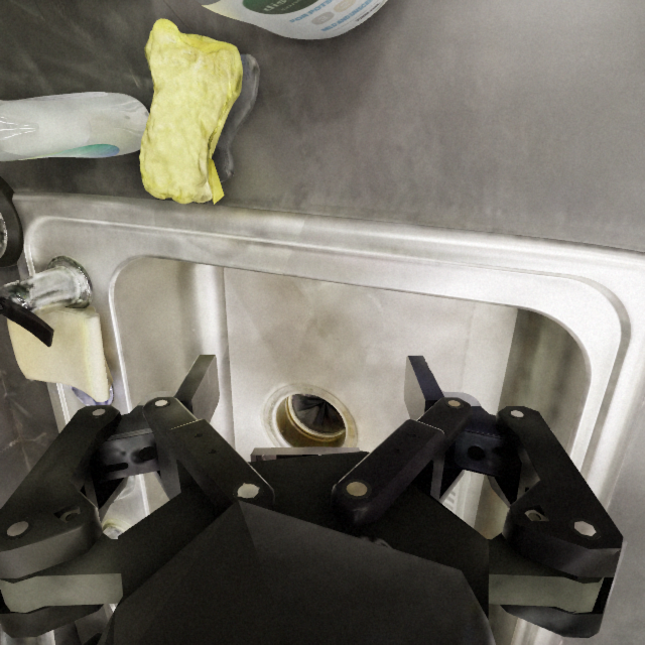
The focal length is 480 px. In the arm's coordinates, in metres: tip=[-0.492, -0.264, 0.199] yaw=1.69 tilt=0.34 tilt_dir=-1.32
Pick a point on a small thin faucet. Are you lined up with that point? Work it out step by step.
Small thin faucet: pixel (18, 313)
Where the gripper would land: (377, 279)
Gap right in the picture ≈ -0.254 m
Gap up in the picture ≈ -0.035 m
Picture right, in the arm's axes = (cos(yaw), sin(yaw)) = (cos(1.69), sin(1.69)) = (-0.119, 0.993)
Picture up, in the arm's axes = (-sin(yaw), cos(yaw)) = (-0.993, -0.119)
Move = gap right * picture right + gap up * picture up = -0.254 * (-0.119, 0.993) + (-0.035) * (-0.993, -0.119) = (0.065, -0.248) m
Target = tip + move = (-0.492, -0.264) + (0.065, -0.248) = (-0.427, -0.512) m
Length of the move = sqrt(0.065^2 + (-0.248)^2) = 0.256 m
Lined up (within 0.02 m)? 0.256 >= 0.02, so no
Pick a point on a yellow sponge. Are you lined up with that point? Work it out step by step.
Yellow sponge: pixel (221, 82)
Where the gripper would land: (377, 279)
Gap right in the picture ≈ -0.096 m
Gap up in the picture ≈ 0.118 m
Picture right, in the arm's axes = (cos(yaw), sin(yaw)) = (cos(1.69), sin(1.69)) = (-0.119, 0.993)
Picture up, in the arm's axes = (-sin(yaw), cos(yaw)) = (-0.993, -0.119)
Move = gap right * picture right + gap up * picture up = -0.096 * (-0.119, 0.993) + 0.118 * (-0.993, -0.119) = (-0.106, -0.109) m
Target = tip + move = (-0.492, -0.264) + (-0.106, -0.109) = (-0.598, -0.373) m
Length of the move = sqrt((-0.106)^2 + (-0.109)^2) = 0.152 m
Lined up (within 0.02 m)? 0.152 >= 0.02, so no
